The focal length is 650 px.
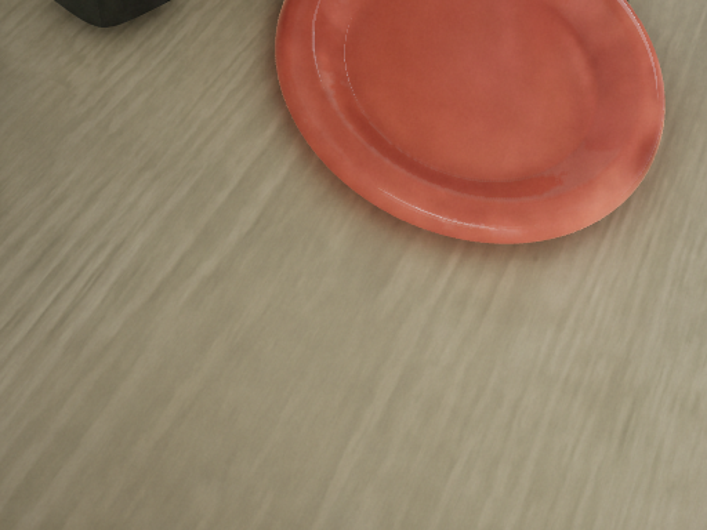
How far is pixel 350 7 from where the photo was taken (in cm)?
22.4

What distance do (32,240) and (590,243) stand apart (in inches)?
6.63

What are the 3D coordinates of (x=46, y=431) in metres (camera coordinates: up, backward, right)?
(-0.042, -0.164, -0.078)

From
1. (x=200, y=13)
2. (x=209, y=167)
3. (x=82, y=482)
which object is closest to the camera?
(x=82, y=482)

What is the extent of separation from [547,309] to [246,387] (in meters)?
0.09

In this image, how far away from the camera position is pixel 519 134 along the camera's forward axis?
217mm

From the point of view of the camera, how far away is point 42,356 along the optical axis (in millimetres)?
171

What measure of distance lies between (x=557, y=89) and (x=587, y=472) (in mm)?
128

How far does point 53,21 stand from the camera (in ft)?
0.69

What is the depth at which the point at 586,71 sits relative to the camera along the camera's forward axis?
232mm

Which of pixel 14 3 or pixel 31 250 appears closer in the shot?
pixel 31 250

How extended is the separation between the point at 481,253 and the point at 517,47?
3.20 inches

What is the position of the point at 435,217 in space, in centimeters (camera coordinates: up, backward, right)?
(1.4, -19.3, 2.4)

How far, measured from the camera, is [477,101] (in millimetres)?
219

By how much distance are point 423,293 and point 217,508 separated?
0.08 m

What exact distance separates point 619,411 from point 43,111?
0.19 m

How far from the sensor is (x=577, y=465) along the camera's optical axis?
181mm

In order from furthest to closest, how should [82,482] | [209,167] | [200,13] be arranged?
[200,13] > [209,167] > [82,482]

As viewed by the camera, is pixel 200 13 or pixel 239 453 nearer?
pixel 239 453

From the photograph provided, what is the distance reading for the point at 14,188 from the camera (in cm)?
18.7

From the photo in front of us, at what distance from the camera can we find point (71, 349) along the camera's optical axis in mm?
172

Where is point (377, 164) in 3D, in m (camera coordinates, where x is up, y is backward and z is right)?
(0.030, -0.195, 0.007)

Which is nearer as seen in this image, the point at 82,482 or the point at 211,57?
the point at 82,482
